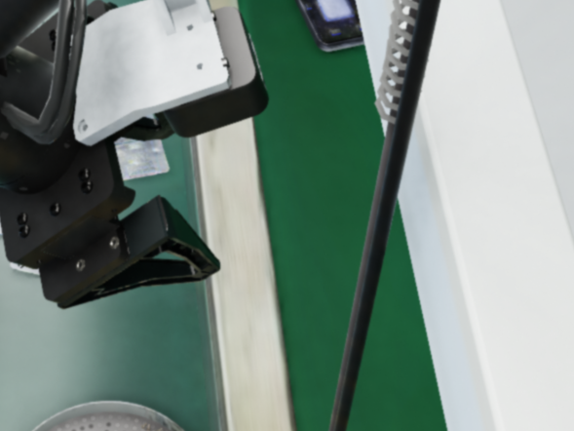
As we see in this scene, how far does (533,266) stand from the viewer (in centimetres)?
29.1

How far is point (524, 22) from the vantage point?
0.339 meters

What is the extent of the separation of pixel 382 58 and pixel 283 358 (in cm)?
49.7

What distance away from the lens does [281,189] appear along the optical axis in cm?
92.6

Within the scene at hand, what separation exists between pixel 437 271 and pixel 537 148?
40 mm

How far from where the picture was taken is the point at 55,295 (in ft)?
1.741

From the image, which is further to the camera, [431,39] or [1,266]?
[1,266]

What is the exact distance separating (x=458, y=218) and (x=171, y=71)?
222mm

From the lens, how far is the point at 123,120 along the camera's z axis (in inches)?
19.43

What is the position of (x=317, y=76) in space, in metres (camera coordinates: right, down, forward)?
(0.024, -0.110, 0.994)

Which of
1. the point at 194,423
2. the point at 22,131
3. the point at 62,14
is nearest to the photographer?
the point at 62,14

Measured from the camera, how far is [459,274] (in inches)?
11.40

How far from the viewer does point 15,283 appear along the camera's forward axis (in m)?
0.852

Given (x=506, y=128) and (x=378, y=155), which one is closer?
(x=506, y=128)

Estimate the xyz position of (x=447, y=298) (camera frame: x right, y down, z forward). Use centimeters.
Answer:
(3.8, 2.0, 29.9)

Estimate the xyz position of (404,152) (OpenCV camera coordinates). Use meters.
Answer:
(0.028, -0.015, 0.295)

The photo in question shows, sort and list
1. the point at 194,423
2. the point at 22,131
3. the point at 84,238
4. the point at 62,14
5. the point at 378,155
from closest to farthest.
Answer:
the point at 62,14, the point at 22,131, the point at 84,238, the point at 194,423, the point at 378,155

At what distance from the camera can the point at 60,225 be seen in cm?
51.0

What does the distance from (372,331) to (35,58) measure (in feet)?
1.363

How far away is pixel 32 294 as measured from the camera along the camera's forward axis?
0.848m

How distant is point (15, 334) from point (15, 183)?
1.101ft

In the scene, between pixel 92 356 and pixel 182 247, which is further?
pixel 92 356
